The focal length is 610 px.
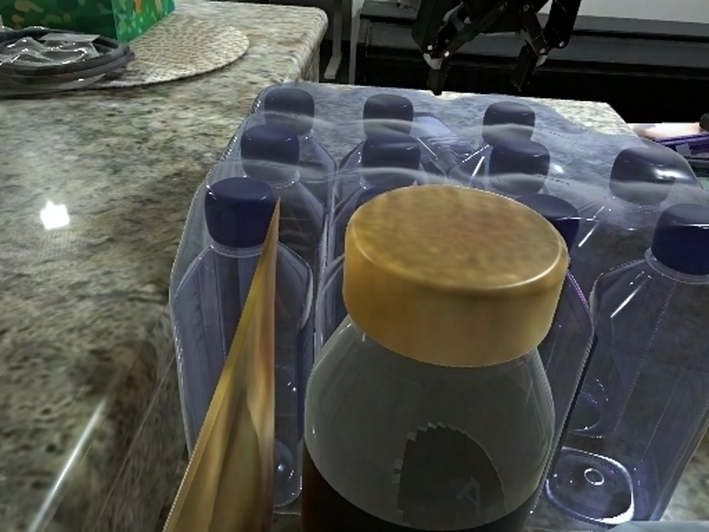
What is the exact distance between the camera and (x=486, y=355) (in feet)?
0.422

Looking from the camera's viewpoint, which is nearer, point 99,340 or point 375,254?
point 375,254

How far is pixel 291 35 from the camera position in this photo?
769 mm

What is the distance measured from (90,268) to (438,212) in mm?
230

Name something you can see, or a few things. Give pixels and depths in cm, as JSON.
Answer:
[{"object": "woven placemat", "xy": [186, 42], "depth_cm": 69.9}, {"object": "golden pouch", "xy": [218, 480], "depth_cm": 12.4}]

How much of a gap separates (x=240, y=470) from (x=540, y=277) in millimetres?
82

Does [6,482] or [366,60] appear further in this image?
[366,60]

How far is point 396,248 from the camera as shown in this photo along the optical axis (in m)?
0.132

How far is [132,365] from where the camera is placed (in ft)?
0.862

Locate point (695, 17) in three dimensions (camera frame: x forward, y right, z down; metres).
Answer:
(1.971, 1.110, -0.808)

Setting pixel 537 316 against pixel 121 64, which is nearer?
pixel 537 316

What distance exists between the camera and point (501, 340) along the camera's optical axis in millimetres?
127

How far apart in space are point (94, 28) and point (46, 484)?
573 mm

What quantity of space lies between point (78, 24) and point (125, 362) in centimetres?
52.2

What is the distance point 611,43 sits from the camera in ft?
5.815

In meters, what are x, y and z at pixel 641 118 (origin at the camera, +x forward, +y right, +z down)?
(2.098, 0.995, -0.511)

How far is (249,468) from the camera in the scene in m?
0.152

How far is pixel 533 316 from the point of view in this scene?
0.420 ft
